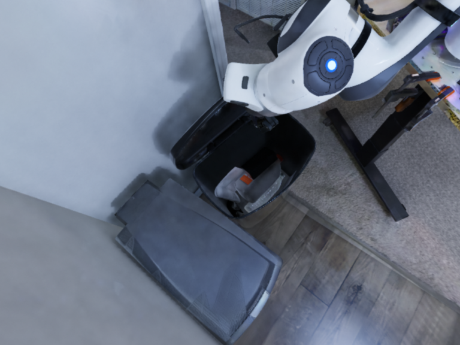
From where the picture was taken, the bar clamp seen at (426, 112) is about 76.2 cm away.
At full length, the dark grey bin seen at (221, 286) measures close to 47.1 cm.
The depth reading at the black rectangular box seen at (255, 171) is 109.4 cm.
